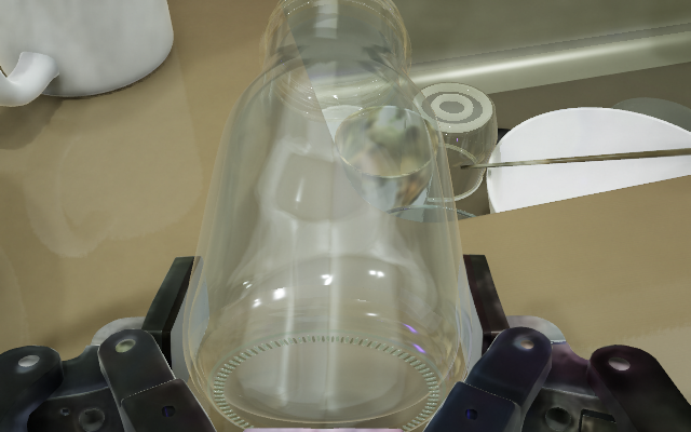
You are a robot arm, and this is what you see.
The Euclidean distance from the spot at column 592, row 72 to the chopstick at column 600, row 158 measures 28cm.
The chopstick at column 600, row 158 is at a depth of 45cm.
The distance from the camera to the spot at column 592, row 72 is 69cm.
